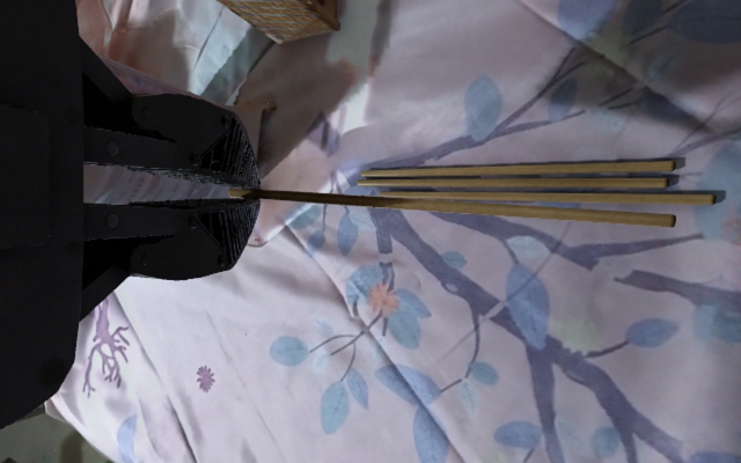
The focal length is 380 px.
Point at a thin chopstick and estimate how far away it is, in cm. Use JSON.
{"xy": [346, 200], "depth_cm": 18.8}
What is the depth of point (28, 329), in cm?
6.3
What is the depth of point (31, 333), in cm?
6.4
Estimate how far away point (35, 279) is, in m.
0.06
